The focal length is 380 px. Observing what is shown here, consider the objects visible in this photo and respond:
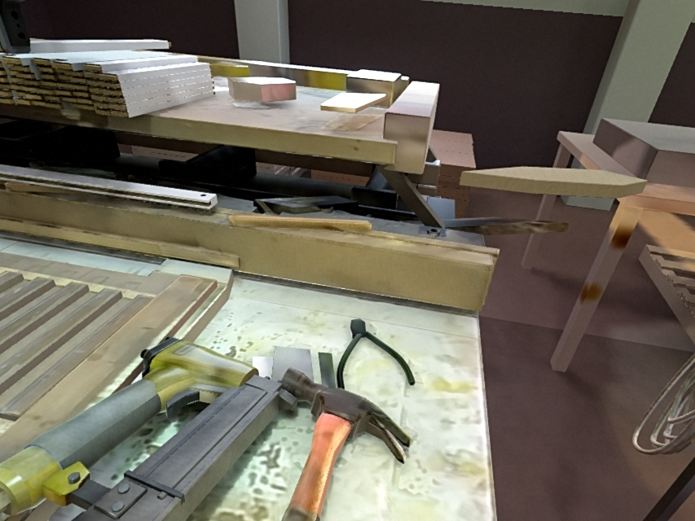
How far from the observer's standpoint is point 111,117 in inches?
23.91

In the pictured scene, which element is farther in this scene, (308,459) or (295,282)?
(295,282)

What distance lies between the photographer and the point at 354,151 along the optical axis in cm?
55.1

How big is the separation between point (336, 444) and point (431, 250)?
275 mm

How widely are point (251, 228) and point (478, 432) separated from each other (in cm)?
37.2

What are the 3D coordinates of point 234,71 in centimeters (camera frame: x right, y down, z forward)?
(-22.2, -37.8, 78.0)

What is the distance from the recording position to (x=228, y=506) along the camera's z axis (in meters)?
0.31

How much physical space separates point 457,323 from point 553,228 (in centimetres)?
34.5

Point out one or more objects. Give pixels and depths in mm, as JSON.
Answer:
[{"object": "pneumatic nail gun", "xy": [170, 474], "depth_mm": 267}, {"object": "white slat", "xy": [114, 46], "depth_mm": 481}, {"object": "white side rail", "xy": [151, 195], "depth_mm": 565}, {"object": "hammer", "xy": [342, 409], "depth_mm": 348}]

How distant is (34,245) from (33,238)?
28 mm

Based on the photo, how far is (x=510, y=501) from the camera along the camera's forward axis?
3.555ft

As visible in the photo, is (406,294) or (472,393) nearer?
(472,393)

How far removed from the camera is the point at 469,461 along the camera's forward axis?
343 mm

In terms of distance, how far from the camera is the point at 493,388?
56.35 inches

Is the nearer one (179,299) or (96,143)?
(179,299)

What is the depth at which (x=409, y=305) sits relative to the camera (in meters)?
0.54

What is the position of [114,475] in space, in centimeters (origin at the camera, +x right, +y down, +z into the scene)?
(-19.1, 17.8, 33.2)

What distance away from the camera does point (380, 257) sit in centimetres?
50.3
